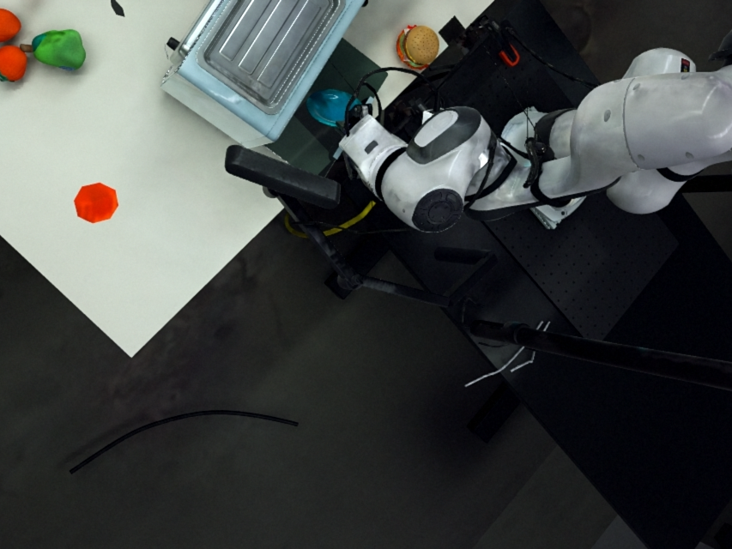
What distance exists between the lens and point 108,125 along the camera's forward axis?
4.458ft

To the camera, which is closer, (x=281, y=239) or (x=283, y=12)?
(x=283, y=12)

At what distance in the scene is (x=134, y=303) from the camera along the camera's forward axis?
1397 mm

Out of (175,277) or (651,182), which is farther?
(175,277)

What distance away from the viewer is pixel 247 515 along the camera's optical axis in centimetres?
230.5

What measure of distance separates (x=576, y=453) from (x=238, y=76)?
1070 millimetres

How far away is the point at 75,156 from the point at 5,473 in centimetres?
108.5

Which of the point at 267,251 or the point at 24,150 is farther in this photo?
the point at 267,251

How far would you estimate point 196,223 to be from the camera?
1.426 meters

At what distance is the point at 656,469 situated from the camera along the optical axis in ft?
6.027

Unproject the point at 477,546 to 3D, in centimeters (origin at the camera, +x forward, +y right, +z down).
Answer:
(260.2, 35.4, 86.6)

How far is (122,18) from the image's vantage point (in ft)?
4.442

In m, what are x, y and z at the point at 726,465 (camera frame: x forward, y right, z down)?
(1.913, 0.839, 0.445)

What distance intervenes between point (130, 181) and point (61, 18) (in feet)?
0.921

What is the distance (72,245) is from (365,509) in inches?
55.46

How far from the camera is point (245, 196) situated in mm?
1455

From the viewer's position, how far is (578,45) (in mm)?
2599
